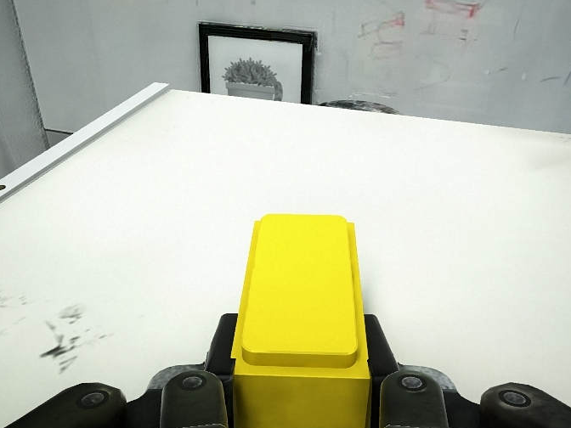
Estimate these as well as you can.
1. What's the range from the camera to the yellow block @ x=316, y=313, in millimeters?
roughly 136 mm
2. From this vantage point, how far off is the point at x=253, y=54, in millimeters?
roughly 1222 mm
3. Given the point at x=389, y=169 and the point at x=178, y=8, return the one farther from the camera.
the point at x=178, y=8
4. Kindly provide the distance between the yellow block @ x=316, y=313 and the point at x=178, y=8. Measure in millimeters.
roughly 1232 mm
